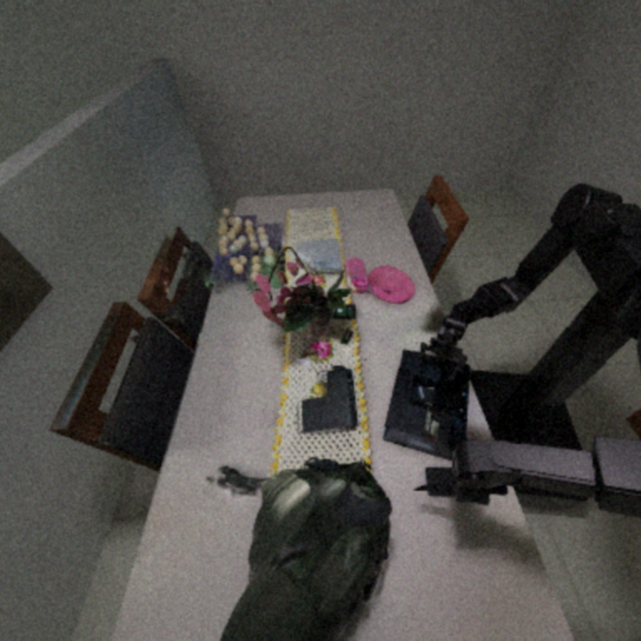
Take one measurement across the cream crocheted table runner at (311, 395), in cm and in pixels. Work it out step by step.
Real size ≈ 27.8 cm
Edges: (282, 399), (363, 390)
Apparent size = √((363 − 282)² + (399 − 390)²) = 81 px
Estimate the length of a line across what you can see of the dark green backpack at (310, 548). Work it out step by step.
Real size ≈ 30.4 cm
Edges: (249, 549), (387, 548)
Apparent size = √((387 − 249)² + (549 − 548)²) = 138 px
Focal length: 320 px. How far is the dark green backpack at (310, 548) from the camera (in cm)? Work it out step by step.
Distance from the camera = focal length × real size / apparent size = 320 × 30.4 / 138 = 70.5 cm
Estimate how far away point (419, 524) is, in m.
0.837
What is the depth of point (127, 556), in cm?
142.8
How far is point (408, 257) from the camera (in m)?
1.575
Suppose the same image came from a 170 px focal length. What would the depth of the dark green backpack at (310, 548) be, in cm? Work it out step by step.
Distance from the camera = focal length × real size / apparent size = 170 × 30.4 / 138 = 37.4 cm
